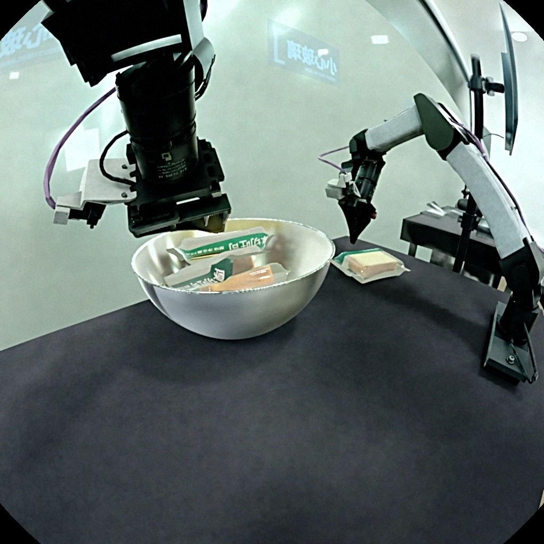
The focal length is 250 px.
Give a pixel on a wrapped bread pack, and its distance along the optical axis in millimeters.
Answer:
(353, 263), 504 millimeters

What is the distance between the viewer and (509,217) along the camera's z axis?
236mm

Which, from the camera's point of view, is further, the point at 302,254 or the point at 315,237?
the point at 302,254

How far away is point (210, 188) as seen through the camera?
21.1 centimetres

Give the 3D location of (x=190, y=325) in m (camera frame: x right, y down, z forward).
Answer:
(-0.090, 0.060, 0.258)

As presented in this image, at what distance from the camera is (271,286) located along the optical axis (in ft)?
0.728

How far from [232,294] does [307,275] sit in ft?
0.259

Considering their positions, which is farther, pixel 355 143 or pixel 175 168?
pixel 355 143

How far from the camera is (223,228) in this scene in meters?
0.293

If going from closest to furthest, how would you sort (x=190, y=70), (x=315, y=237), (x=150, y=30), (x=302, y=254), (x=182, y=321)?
(x=150, y=30) → (x=190, y=70) → (x=182, y=321) → (x=315, y=237) → (x=302, y=254)

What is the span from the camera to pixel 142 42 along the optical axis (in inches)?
3.37

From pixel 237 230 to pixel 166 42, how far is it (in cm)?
38.0

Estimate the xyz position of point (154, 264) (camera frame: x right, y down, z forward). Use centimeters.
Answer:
(-18.6, -1.2, 35.9)

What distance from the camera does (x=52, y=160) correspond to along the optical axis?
156mm

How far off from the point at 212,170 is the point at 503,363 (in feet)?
1.428

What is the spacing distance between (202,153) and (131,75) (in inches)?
5.09

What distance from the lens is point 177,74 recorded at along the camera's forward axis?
0.114 metres

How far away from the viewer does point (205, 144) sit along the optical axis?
0.773ft
